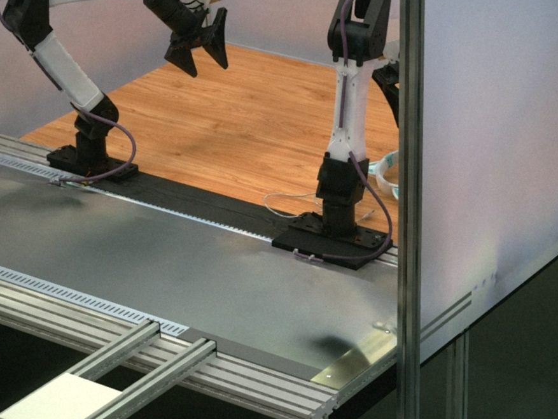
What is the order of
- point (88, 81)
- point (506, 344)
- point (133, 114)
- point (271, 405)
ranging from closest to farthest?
point (271, 405) → point (88, 81) → point (133, 114) → point (506, 344)

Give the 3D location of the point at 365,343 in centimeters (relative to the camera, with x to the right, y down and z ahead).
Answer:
(14.9, 23.1, 352.5)

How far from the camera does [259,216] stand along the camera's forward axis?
400.4 cm

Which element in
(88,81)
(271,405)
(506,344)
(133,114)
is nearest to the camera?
(271,405)

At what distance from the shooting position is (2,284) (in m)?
3.766

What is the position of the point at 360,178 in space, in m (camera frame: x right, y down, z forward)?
(0.153, -0.058, 3.839)

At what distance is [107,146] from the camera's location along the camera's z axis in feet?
14.252

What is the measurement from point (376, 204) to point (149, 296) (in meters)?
0.579

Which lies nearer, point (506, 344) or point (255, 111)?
point (255, 111)

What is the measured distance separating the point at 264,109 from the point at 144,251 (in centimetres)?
74.6

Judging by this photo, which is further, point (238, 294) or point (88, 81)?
point (88, 81)

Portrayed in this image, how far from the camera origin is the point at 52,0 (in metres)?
4.001

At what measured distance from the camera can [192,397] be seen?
16.018 ft

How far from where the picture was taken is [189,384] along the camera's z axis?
3.457m

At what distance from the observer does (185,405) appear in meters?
4.848

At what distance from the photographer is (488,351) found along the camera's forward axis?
5.057 metres

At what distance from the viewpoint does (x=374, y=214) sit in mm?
4010

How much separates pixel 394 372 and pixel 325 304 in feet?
0.585

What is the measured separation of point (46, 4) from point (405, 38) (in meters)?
0.981

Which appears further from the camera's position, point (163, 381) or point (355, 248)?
point (355, 248)

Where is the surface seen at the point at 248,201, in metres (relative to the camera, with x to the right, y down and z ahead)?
(-0.061, -0.016, 4.076)

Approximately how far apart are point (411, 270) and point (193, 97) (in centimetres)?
128.1

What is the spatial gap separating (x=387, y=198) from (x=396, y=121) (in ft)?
0.509
